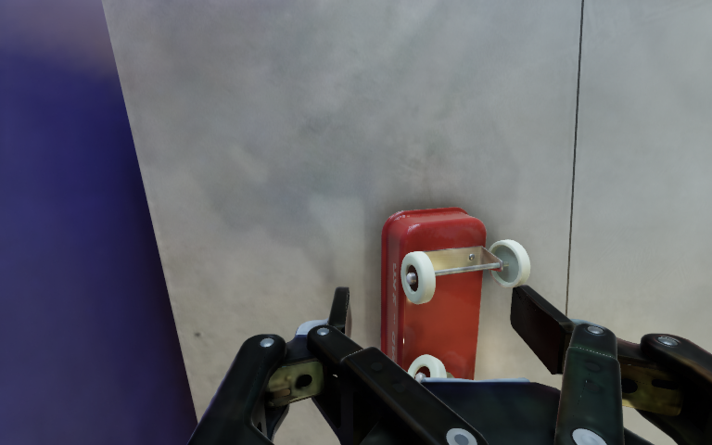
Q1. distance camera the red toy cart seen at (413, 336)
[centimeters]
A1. approx. 14.5cm

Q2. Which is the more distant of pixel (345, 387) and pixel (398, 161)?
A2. pixel (398, 161)

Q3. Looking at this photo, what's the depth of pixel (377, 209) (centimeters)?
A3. approx. 16.5cm

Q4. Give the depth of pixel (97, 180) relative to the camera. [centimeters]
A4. approx. 17.5cm

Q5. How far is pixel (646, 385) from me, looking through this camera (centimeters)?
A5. approx. 9.9cm

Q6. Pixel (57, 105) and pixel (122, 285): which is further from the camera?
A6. pixel (122, 285)

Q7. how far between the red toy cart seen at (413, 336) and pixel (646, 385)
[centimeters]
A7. approx. 8.0cm

